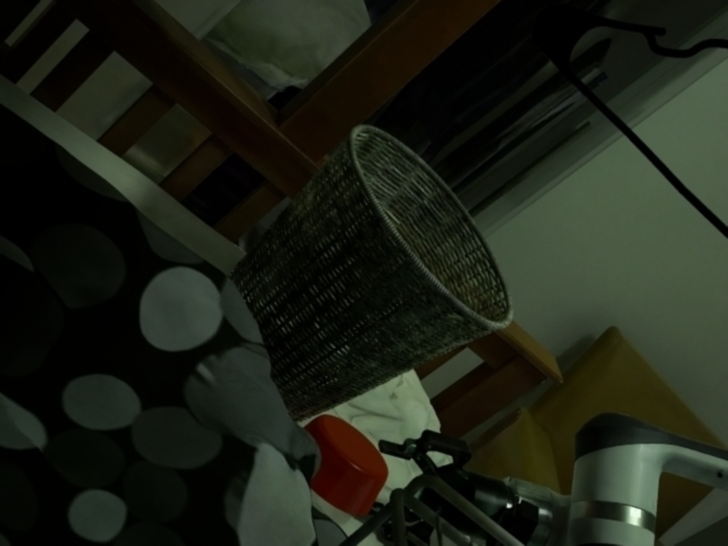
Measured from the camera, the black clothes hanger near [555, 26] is 79.1 cm away.
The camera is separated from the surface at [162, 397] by 86.1 cm.
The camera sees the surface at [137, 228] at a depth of 90.8 cm.
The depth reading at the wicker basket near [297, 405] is 107.9 cm.
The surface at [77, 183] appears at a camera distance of 89.5 cm.
